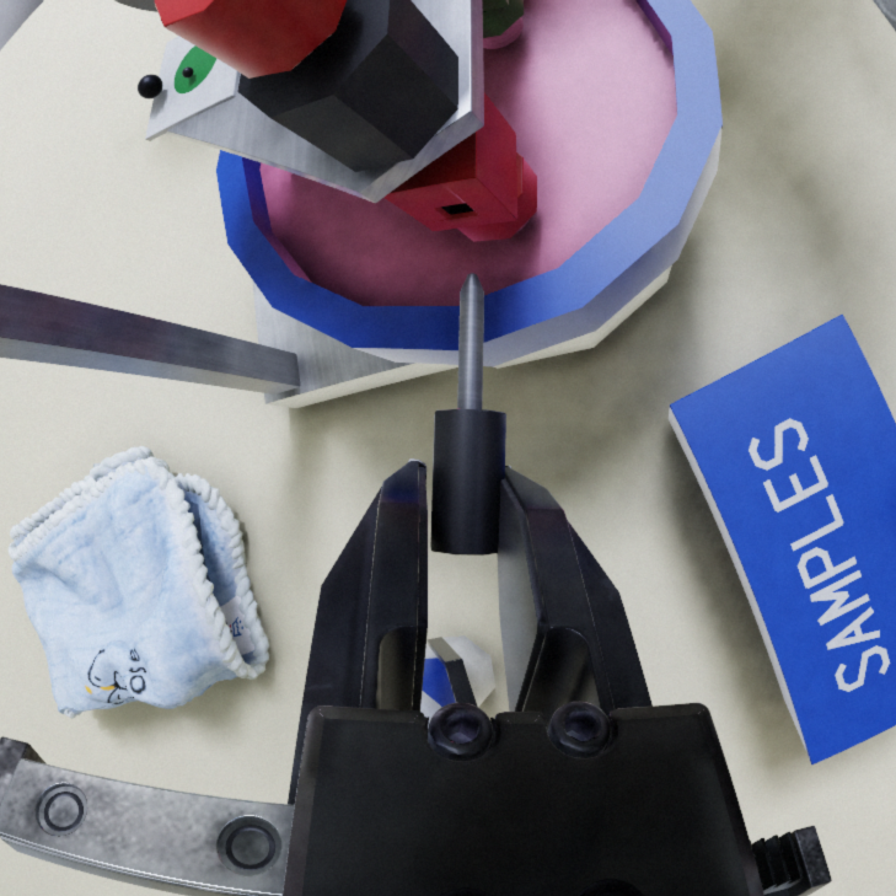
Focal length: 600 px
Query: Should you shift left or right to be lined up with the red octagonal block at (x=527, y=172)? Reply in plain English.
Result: Going by the photo, right.
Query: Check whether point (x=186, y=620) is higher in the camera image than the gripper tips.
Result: Nope.
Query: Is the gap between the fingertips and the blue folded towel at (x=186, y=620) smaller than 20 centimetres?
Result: yep
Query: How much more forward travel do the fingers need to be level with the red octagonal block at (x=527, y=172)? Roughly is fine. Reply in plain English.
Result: Still 5 centimetres.
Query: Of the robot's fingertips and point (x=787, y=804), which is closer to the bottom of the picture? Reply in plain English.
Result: Point (x=787, y=804) is closer to the bottom edge than the robot's fingertips.
